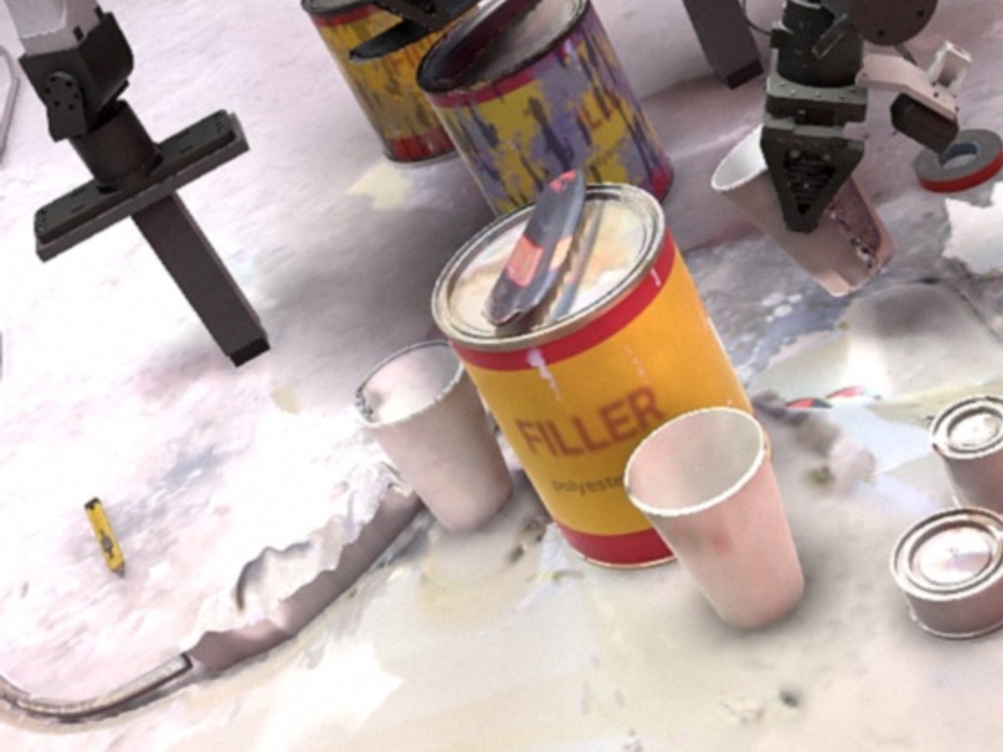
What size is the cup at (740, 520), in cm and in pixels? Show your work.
Physical size ≈ 13.5 cm
Edges: (665, 424), (800, 597)
Apparent size = √((800 - 665)² + (597 - 424)²) = 219 px
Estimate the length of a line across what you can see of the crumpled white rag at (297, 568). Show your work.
Physical size ≈ 5.5 cm
Edges: (279, 548), (329, 604)
Apparent size = √((329 - 279)² + (604 - 548)²) = 75 px
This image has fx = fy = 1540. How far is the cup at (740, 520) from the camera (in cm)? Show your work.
Depth = focal length · physical size / apparent size = 1540 · 13.5 / 219 = 94.9 cm
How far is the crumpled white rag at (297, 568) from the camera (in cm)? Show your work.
Depth = focal length · physical size / apparent size = 1540 · 5.5 / 75 = 112.9 cm
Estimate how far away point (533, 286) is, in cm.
97.5
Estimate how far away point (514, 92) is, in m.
1.297
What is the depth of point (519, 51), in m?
1.321
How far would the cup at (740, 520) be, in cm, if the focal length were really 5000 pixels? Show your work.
Depth = focal length · physical size / apparent size = 5000 · 13.5 / 219 = 308.2 cm
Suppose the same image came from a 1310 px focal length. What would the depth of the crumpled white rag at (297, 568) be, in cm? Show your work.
Depth = focal length · physical size / apparent size = 1310 · 5.5 / 75 = 96.1 cm
